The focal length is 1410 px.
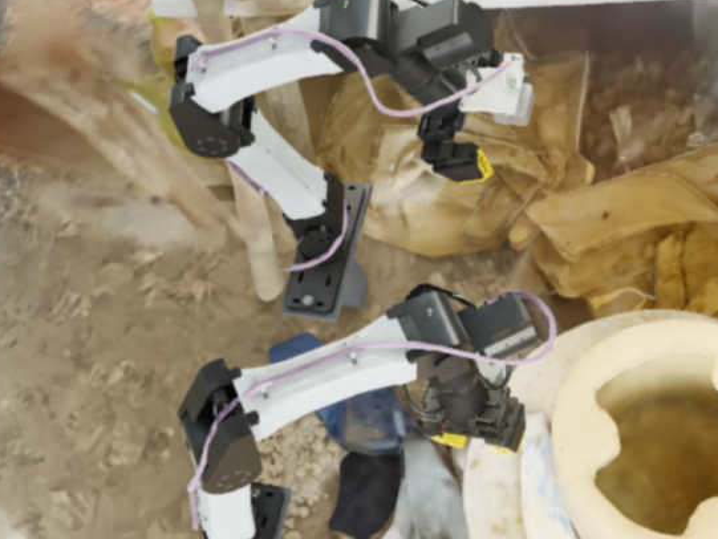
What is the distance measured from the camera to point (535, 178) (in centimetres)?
204.8

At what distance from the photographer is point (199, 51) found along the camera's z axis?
5.152 feet

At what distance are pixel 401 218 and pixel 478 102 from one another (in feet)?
2.016

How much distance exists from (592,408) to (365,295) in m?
0.611

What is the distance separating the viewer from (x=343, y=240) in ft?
6.360

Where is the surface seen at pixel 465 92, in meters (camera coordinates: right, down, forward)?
(0.108, -0.180, 1.425)

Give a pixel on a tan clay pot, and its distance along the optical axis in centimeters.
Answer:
(709, 446), 169.3 centimeters

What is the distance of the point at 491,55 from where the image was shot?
1.593 meters

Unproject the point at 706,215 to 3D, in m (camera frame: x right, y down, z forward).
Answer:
(0.493, -0.076, 1.974)

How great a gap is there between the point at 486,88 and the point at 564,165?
1.876 ft

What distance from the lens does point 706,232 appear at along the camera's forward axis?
2.002 m

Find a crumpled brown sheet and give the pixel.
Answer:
(689, 206)

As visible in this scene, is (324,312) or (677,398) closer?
(677,398)

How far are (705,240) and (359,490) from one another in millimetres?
608

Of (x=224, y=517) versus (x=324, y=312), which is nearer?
(x=224, y=517)

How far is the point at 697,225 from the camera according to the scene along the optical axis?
1992 millimetres

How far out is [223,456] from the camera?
1.401 m

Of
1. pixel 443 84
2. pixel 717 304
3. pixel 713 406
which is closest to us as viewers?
pixel 443 84

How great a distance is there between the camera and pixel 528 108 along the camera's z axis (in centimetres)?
153.3
